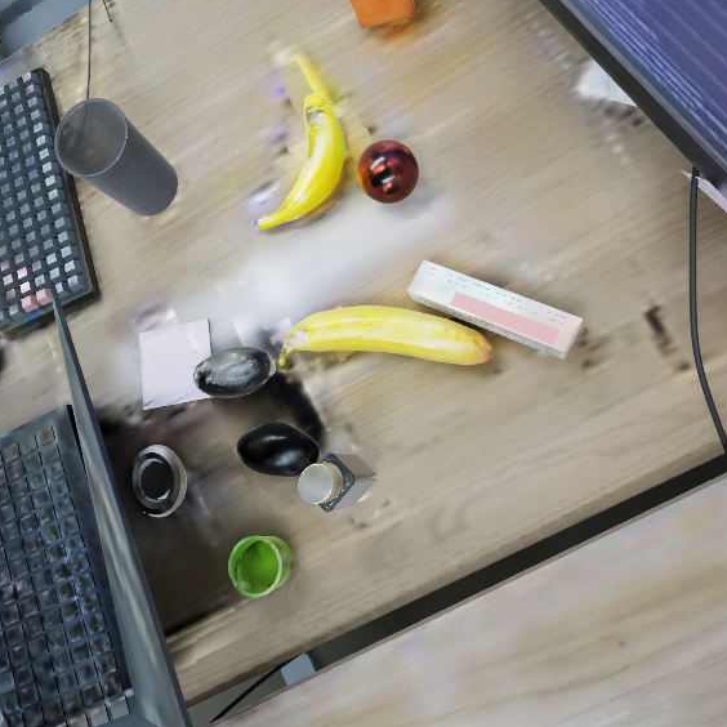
[INFO] lens-to-banana @ x=317, y=177 distance (m): 0.564
[INFO] the black keyboard @ x=3, y=173 z-depth (m): 0.670
[INFO] real distance the dark grey cup @ x=98, y=126 to the black keyboard @ x=3, y=173 (m): 0.158
[INFO] distance from camera to the white package @ x=440, y=281 (m): 0.513
[INFO] the banana @ x=317, y=177–the white package @ x=440, y=281 distance (m): 0.159
